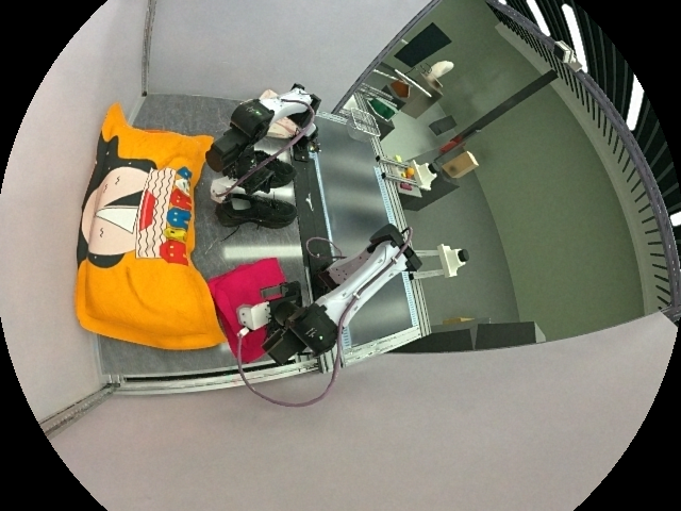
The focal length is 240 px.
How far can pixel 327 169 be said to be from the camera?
1.018 m

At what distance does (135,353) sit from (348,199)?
985 millimetres

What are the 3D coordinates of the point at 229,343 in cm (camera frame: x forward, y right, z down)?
(61.0, -32.4, 25.5)

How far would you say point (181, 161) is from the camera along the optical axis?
555mm

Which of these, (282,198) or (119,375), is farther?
(282,198)

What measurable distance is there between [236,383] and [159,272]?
40.5cm

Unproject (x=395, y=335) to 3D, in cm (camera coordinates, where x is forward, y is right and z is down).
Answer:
(93.8, 22.8, 33.5)

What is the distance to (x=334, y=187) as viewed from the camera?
1.007 meters

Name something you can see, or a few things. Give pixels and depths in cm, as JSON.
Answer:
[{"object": "clear tub", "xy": [361, 124], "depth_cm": 125.8}, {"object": "orange cloth", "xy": [155, 228], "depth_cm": 47.4}, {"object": "black shoe", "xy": [282, 213], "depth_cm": 75.8}]

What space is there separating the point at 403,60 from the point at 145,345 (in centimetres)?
157.2

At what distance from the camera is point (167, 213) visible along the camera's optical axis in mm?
502

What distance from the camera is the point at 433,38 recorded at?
753 millimetres

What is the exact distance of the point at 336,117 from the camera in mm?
1190

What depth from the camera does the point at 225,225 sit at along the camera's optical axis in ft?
2.263

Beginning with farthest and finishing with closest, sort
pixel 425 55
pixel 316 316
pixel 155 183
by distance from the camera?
1. pixel 425 55
2. pixel 155 183
3. pixel 316 316

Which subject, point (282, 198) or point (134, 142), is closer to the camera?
point (134, 142)

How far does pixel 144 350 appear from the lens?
0.465 m

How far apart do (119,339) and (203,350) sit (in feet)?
0.839
